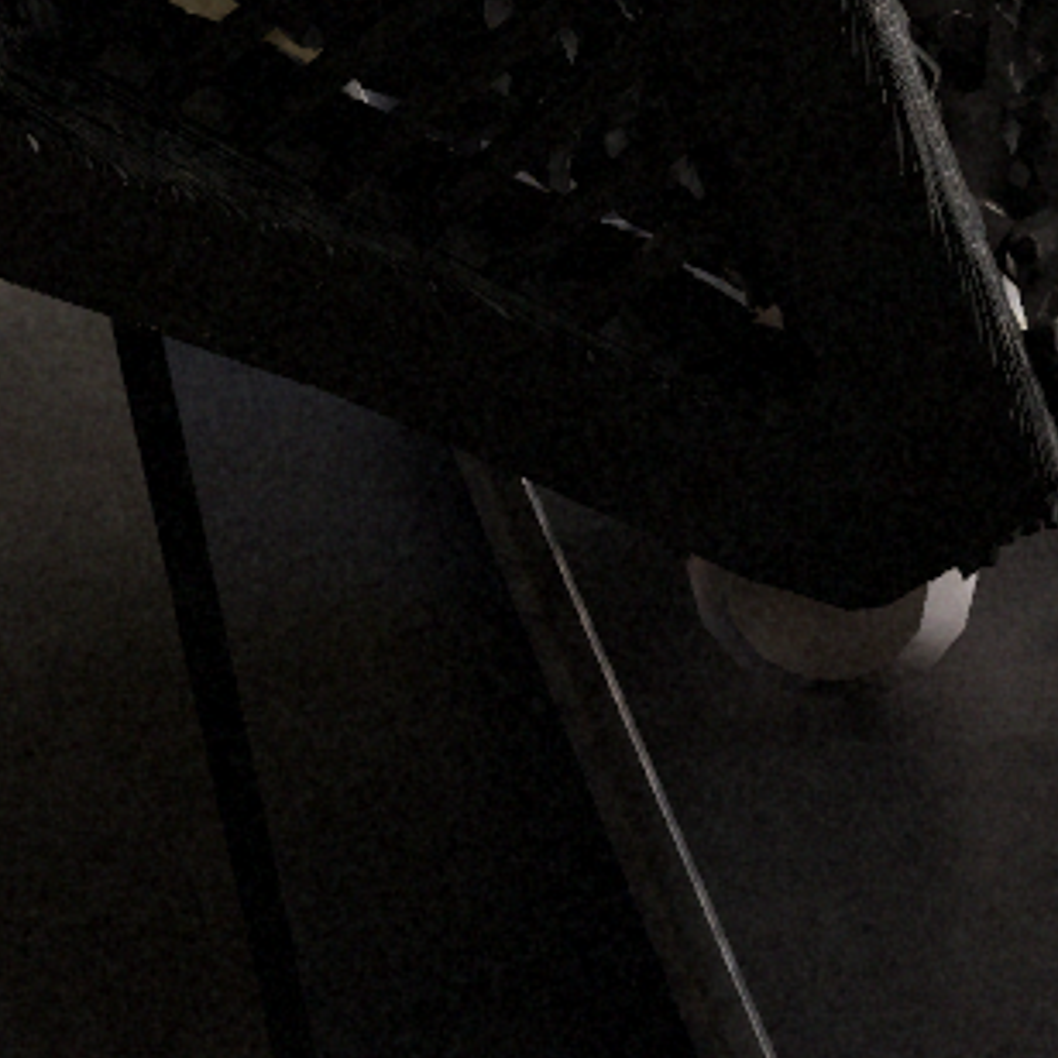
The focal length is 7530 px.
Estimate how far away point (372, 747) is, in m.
0.424
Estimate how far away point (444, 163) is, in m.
0.405
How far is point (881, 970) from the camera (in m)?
0.386
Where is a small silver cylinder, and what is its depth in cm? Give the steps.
Location: (812, 640)
Opposite edges: (704, 623), (957, 638)
Apparent size = sqrt((957 - 704)^2 + (638 - 623)^2) = 253 px
Real size: about 1.4 cm
Depth = focal length * real size / apparent size = 7530 * 1.4 / 253 = 41.7 cm
